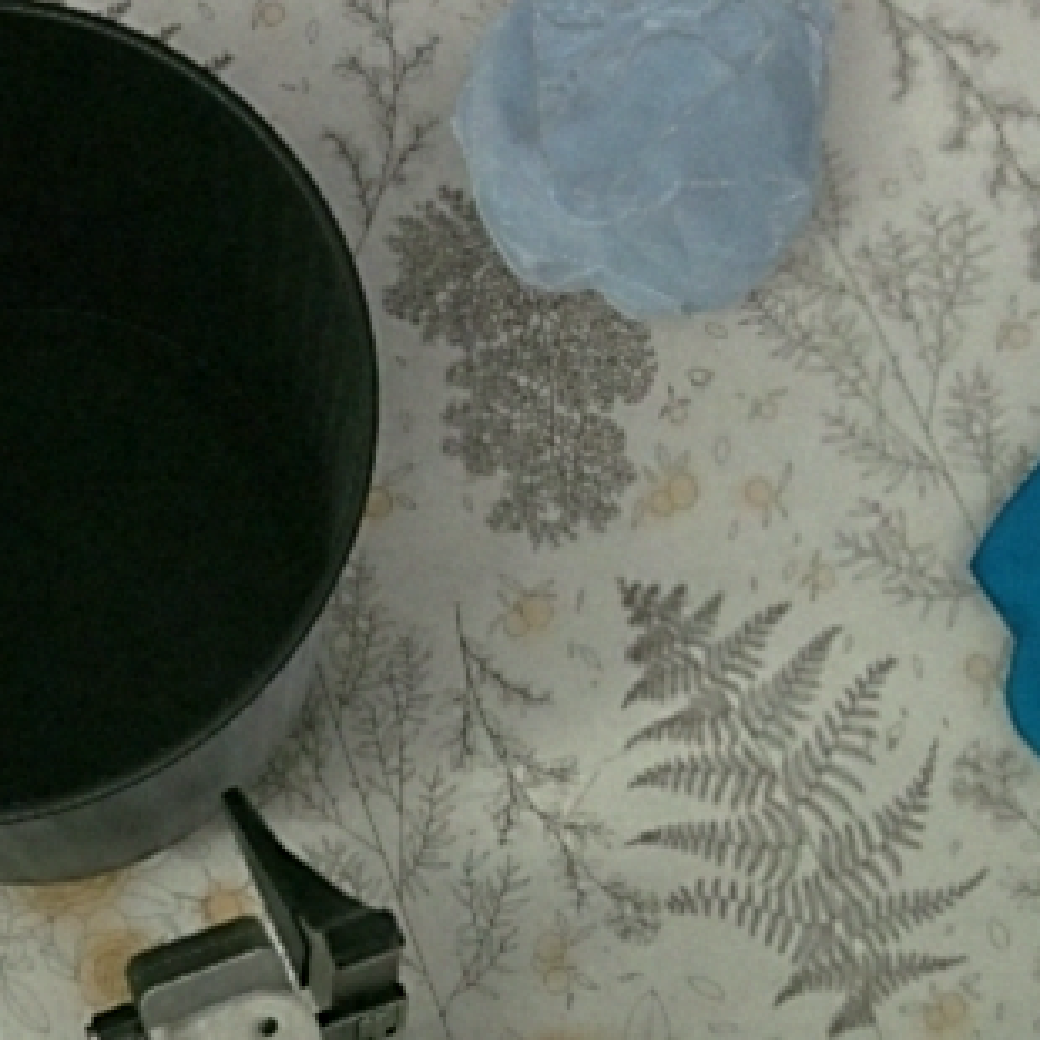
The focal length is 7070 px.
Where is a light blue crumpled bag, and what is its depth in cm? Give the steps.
Pixel: (578, 115)
Edges: (451, 117), (821, 157)
Apparent size = √((821 - 451)² + (157 - 117)²) = 372 px
True size ≈ 12.0 cm
Distance = focal length × true size / apparent size = 7070 × 12.0 / 372 = 228.1 cm
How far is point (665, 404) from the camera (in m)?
2.231
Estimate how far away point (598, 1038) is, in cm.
217.9
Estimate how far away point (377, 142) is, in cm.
225.6
